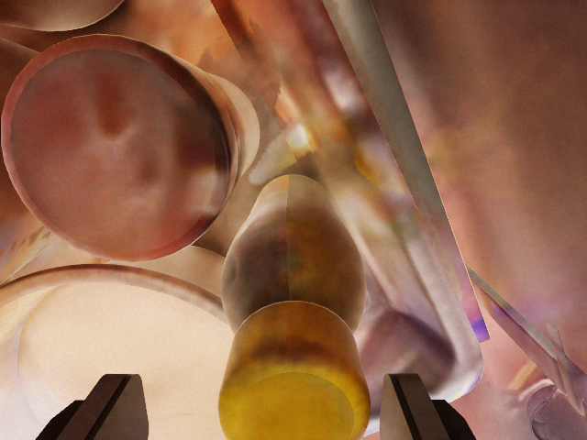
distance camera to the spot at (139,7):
186 millimetres
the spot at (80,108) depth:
94 millimetres
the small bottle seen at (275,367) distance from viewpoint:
68 millimetres
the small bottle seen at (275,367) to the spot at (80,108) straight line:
83 millimetres
